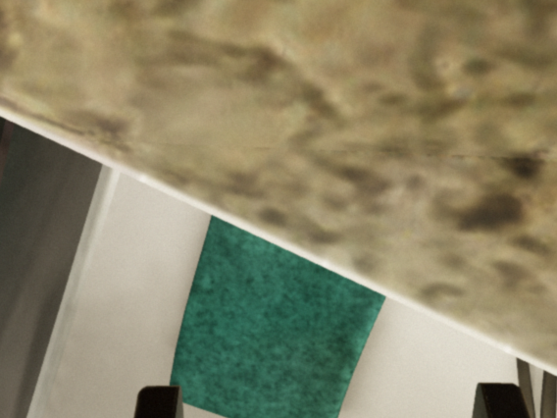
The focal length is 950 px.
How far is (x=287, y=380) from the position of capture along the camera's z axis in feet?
1.227

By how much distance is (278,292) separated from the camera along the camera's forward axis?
0.357 meters

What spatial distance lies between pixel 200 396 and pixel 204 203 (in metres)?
0.207

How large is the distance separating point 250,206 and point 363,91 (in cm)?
3.5

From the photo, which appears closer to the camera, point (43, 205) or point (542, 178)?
point (542, 178)

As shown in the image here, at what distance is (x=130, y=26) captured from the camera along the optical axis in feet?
0.605

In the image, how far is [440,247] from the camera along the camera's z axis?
7.45 inches

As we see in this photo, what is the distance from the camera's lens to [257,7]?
17.7 centimetres

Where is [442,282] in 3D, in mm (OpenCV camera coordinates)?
(33, 15, 193)

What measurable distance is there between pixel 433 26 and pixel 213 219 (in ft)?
0.622

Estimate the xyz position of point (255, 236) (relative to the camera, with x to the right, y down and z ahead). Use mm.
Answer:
(-8, 10, 348)

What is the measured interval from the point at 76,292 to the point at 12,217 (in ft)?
0.410

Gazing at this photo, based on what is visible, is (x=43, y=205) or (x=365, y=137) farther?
(x=43, y=205)

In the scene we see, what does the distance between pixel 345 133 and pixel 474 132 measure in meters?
0.024

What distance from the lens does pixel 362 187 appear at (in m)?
0.188

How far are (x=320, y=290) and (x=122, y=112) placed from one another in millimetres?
172

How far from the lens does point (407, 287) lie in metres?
0.195

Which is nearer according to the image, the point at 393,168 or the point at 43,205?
the point at 393,168

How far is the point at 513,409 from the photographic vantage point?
14.3 centimetres

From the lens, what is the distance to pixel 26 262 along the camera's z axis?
325 millimetres

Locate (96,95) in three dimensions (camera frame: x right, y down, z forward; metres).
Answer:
(-0.036, -0.023, 0.193)
